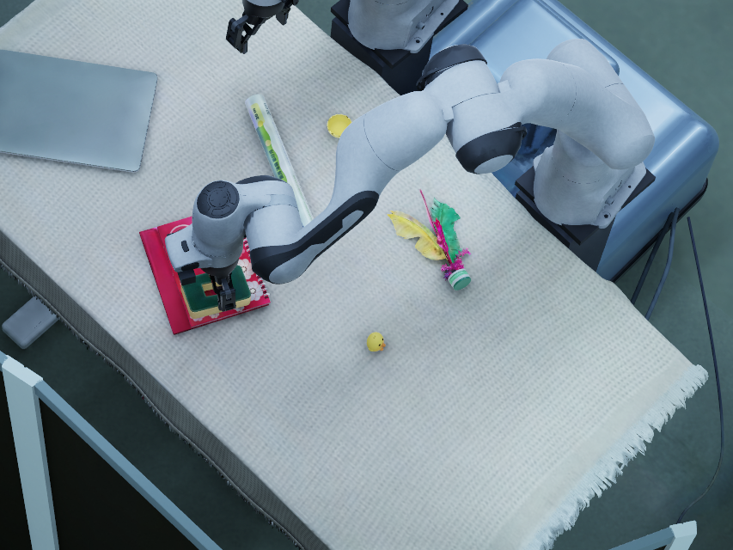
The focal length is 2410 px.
Please report the distance between the lens and the spot at x=430, y=43. Write numbers in words.
Four hundred sixty-eight centimetres.
I want to know how far the grey laptop at x=70, y=119 is from the colourful feather shuttlecock at x=449, y=216. Write numbers in words.
Seventy-two centimetres.
The grey laptop at x=70, y=119 is further than the spot at x=408, y=146 by how much? Write numbers in words.
Fifty-eight centimetres.
Say the depth of the spot at x=410, y=122. Write numbers in words.
Three hundred eighty-six centimetres.
For the log: distance between the spot at x=408, y=146 and the spot at x=721, y=446? Write numbers in words.
One hundred thirty-seven centimetres.
What's the depth to the colourful feather shuttlecock at x=449, y=216? Write numbers in words.
Four hundred forty-four centimetres.
Let me know the depth of the spot at x=437, y=317. Write numbers in words.
Four hundred thirty-five centimetres.
